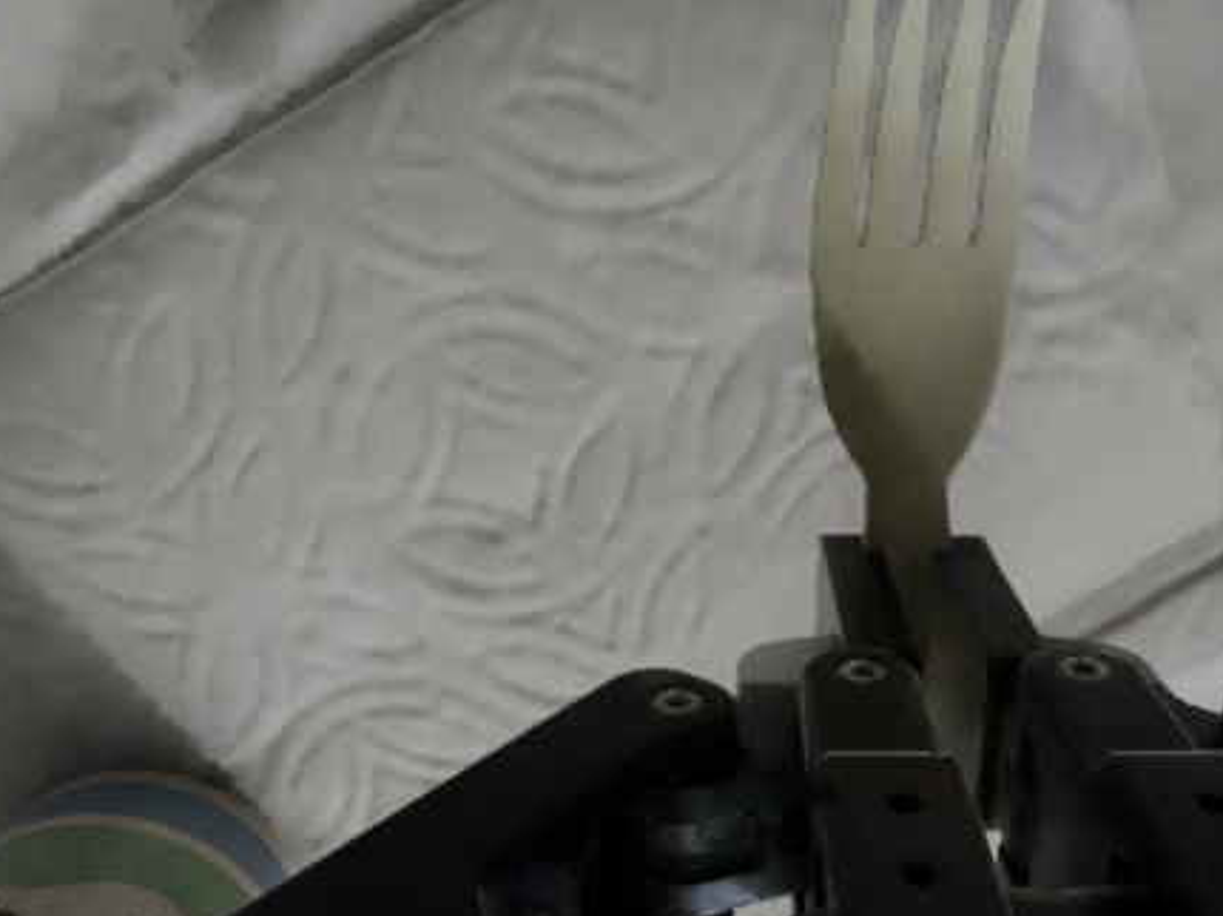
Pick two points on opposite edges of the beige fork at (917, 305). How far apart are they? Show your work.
Real size: about 2.5 cm
Opposite edges: (811, 294), (1009, 316)
Apparent size = sqrt((1009 - 811)^2 + (316 - 294)^2) = 199 px
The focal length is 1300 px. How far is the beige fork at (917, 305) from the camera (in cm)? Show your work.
Depth = focal length * real size / apparent size = 1300 * 2.5 / 199 = 16.3 cm
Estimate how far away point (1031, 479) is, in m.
0.23
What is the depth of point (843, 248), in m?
0.16
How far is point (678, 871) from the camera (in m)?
0.12
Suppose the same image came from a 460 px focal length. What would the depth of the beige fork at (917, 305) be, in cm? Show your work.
Depth = focal length * real size / apparent size = 460 * 2.5 / 199 = 5.8 cm
